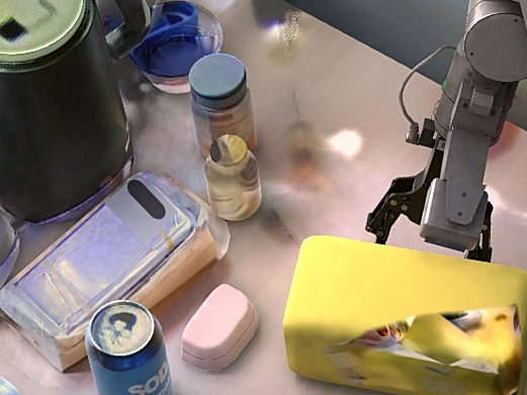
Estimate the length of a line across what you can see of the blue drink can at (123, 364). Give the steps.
Physical span ≈ 6.4 cm
Endpoints: (92, 371), (166, 356)
Span in the image = √((166 - 92)² + (371 - 356)²) = 76 px
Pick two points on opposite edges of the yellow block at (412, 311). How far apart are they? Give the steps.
Physical span ≈ 13.0 cm
Endpoints: (398, 393), (423, 251)
Span in the image = √((423 - 398)² + (393 - 251)²) = 144 px
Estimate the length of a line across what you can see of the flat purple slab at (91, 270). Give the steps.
Physical span ≈ 17.4 cm
Endpoints: (33, 324), (170, 198)
Span in the image = √((170 - 33)² + (324 - 198)²) = 186 px
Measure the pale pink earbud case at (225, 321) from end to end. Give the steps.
Physical span ≈ 7.8 cm
Endpoints: (193, 365), (245, 295)
Span in the image = √((245 - 193)² + (365 - 295)²) = 87 px
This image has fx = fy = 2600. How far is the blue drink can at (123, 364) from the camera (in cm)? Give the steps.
Depth = focal length · physical span / span in the image = 2600 · 6.4 / 76 = 218.9 cm
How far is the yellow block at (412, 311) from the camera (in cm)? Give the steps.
Depth = focal length · physical span / span in the image = 2600 · 13.0 / 144 = 234.7 cm
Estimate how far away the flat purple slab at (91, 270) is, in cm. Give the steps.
Depth = focal length · physical span / span in the image = 2600 · 17.4 / 186 = 243.2 cm
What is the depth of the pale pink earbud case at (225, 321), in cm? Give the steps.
Depth = focal length · physical span / span in the image = 2600 · 7.8 / 87 = 233.1 cm
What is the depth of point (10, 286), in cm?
231.5
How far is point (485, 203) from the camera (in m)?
2.07
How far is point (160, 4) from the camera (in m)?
2.46
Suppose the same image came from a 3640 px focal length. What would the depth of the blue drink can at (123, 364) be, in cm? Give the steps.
Depth = focal length · physical span / span in the image = 3640 · 6.4 / 76 = 306.5 cm
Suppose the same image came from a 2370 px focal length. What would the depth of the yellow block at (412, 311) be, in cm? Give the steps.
Depth = focal length · physical span / span in the image = 2370 · 13.0 / 144 = 214.0 cm
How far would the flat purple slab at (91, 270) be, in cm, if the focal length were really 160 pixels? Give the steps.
Depth = focal length · physical span / span in the image = 160 · 17.4 / 186 = 15.0 cm
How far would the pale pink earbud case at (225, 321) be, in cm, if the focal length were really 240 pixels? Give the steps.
Depth = focal length · physical span / span in the image = 240 · 7.8 / 87 = 21.5 cm
